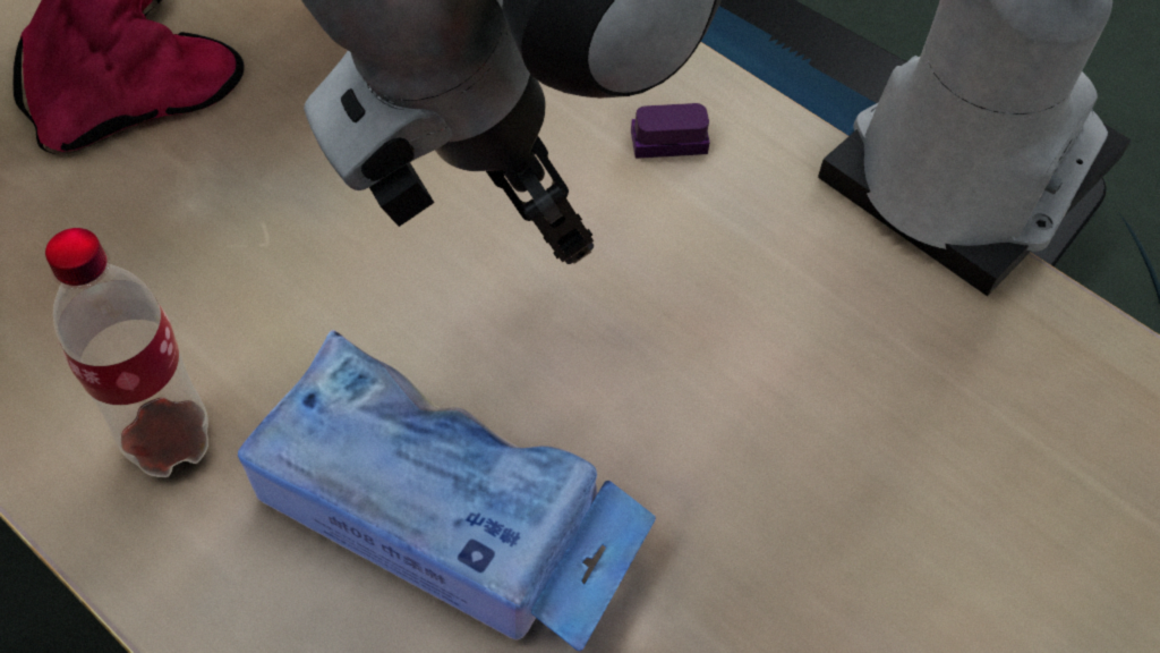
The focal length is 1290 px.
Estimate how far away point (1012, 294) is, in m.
1.022
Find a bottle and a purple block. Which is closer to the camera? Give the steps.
Bottle: at (143, 400), depth: about 81.5 cm
Purple block: at (659, 137), depth: about 106.7 cm
Compare the depths: 81.5 < 106.7
Answer: bottle
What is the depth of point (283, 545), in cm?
88.4
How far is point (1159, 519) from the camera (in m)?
0.918
